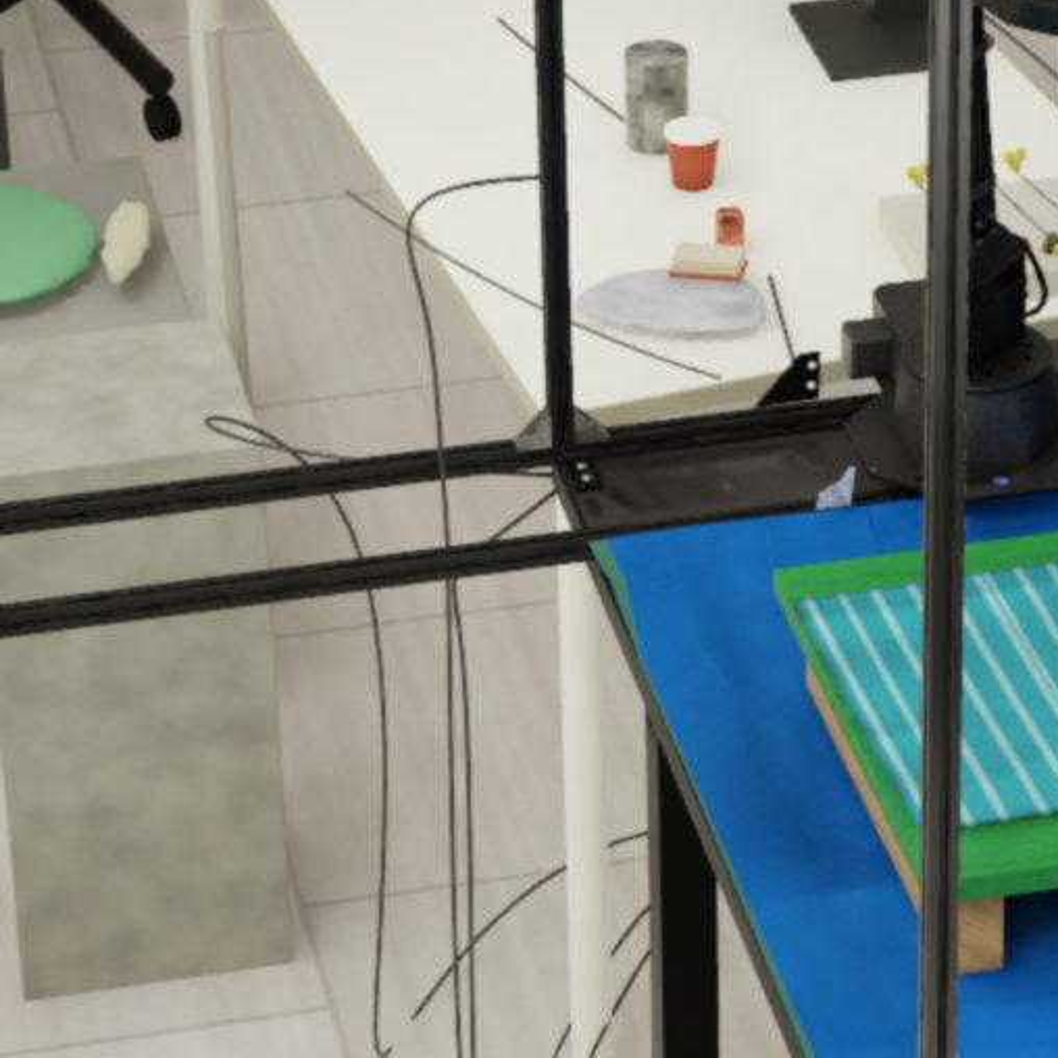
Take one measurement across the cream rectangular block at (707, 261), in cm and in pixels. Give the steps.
Real size: about 6.8 cm
Opposite edges: (671, 259), (747, 264)
Size in the image = sqrt((747 - 671)^2 + (264 - 259)^2) = 76 px
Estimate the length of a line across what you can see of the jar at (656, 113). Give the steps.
Real size: about 10.8 cm
Opposite edges: (656, 40), (656, 156)
Size in the image = 156 - 40 = 116 px
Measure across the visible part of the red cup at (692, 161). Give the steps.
Real size: about 6.9 cm
Opposite edges: (692, 116), (692, 191)
Size in the image = 191 - 116 = 75 px
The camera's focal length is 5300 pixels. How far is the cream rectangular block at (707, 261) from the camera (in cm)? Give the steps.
Depth = focal length * real size / size in the image = 5300 * 6.8 / 76 = 474.2 cm
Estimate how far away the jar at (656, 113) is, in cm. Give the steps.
Depth = focal length * real size / size in the image = 5300 * 10.8 / 116 = 493.4 cm
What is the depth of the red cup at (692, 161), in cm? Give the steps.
Depth = focal length * real size / size in the image = 5300 * 6.9 / 75 = 487.6 cm
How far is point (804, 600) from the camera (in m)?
3.983
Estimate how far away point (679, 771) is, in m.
3.982
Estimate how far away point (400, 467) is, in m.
4.331
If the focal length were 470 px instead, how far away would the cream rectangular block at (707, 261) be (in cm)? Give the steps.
Depth = focal length * real size / size in the image = 470 * 6.8 / 76 = 42.1 cm
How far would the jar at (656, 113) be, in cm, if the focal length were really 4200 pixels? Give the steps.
Depth = focal length * real size / size in the image = 4200 * 10.8 / 116 = 391.0 cm
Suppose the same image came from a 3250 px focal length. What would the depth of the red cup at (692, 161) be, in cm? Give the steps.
Depth = focal length * real size / size in the image = 3250 * 6.9 / 75 = 299.0 cm
